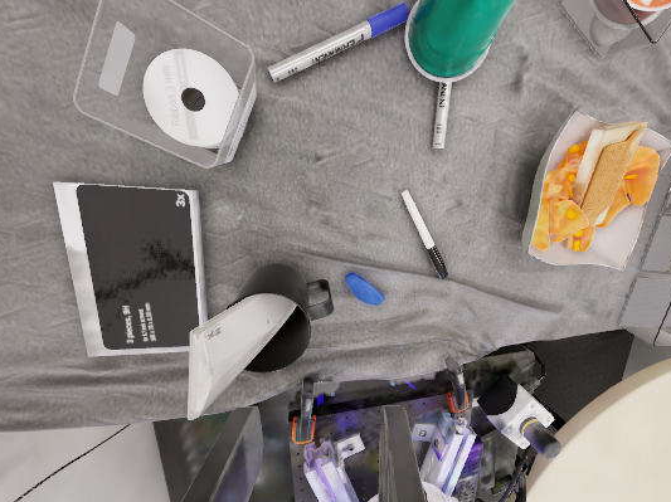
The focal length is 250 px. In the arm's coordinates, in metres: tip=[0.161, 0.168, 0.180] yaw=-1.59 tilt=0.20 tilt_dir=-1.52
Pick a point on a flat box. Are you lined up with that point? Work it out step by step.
Flat box: pixel (131, 262)
Going straight down, the gripper lands at: (308, 248)
Error right in the picture ≈ -0.188 m
Error up in the picture ≈ -0.004 m
Picture right, in the arm's axes = (cos(yaw), sin(yaw)) = (cos(-1.59), sin(-1.59)) = (-0.019, -1.000)
Picture up, in the arm's axes = (-sin(yaw), cos(yaw)) = (1.000, -0.019)
Move = error right * picture right + error up * picture up = -0.188 * (-0.019, -1.000) + (-0.004) * (1.000, -0.019) = (0.000, 0.188) m
Goal = tip + move = (0.161, 0.168) + (0.000, 0.188) = (0.161, 0.356) m
Length of the move = sqrt(0.000^2 + 0.188^2) = 0.188 m
Lined up (within 0.02 m)? 0.188 >= 0.02, so no
